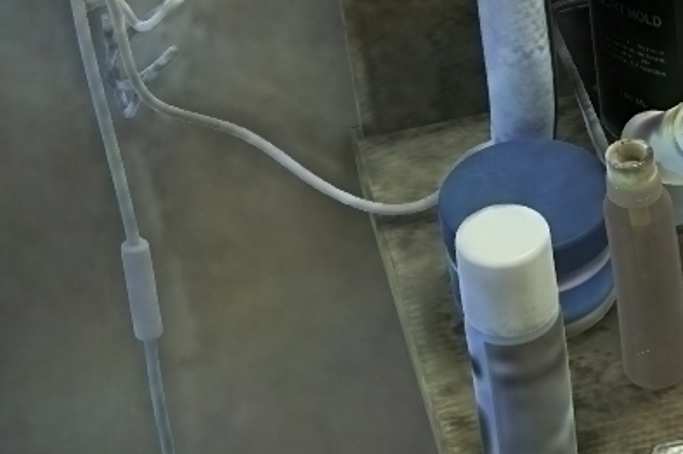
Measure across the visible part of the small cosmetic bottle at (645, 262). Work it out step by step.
True size ≈ 2.6 cm
Endpoints: (611, 267), (679, 259)
Apparent size = sqrt((679 - 611)^2 + (267 - 259)^2) = 68 px
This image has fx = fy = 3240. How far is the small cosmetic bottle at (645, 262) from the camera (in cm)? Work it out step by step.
Distance from the camera = focal length * true size / apparent size = 3240 * 2.6 / 68 = 123.9 cm
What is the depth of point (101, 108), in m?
1.33
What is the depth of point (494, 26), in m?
1.29
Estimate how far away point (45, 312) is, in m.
1.43
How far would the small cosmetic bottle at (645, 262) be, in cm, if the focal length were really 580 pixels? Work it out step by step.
Distance from the camera = focal length * true size / apparent size = 580 * 2.6 / 68 = 22.2 cm
